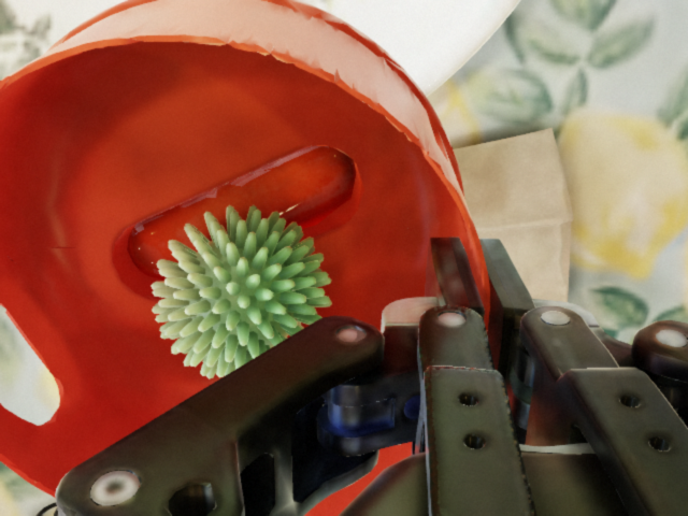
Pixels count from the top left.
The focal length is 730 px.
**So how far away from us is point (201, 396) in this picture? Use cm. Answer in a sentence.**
It's 10.8 cm away.

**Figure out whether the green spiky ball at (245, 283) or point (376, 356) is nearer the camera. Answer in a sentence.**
I'd say point (376, 356).

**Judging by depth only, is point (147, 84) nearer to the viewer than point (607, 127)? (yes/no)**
yes

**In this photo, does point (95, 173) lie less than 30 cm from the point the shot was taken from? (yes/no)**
yes

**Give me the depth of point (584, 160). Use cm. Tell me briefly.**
About 33.4 cm from the camera.

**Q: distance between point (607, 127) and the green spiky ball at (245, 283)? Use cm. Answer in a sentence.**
That's roughly 22.1 cm.

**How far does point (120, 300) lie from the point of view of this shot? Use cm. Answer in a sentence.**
Point (120, 300) sits about 20.8 cm away.

